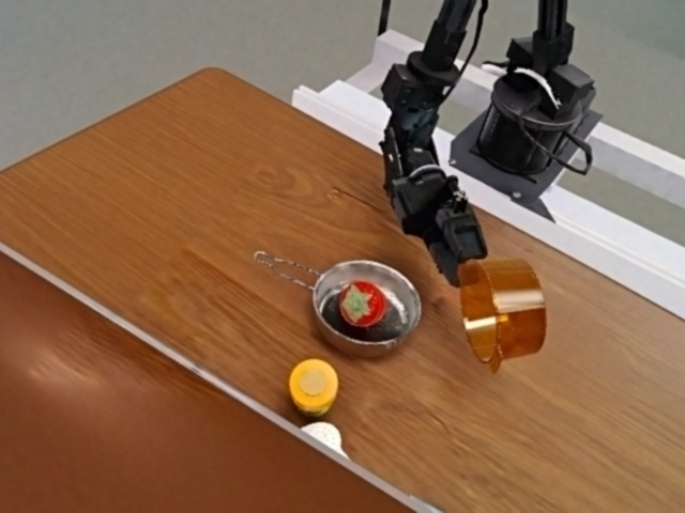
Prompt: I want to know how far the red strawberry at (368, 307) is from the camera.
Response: around 57.1 cm

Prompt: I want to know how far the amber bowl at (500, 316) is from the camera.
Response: around 48.9 cm

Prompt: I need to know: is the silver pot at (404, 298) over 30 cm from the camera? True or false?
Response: true

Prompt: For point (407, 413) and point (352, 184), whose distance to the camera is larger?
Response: point (352, 184)

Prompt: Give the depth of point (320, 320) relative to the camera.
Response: around 57.5 cm

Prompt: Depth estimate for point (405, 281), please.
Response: around 60.8 cm

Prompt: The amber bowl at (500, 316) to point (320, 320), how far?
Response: around 16.1 cm

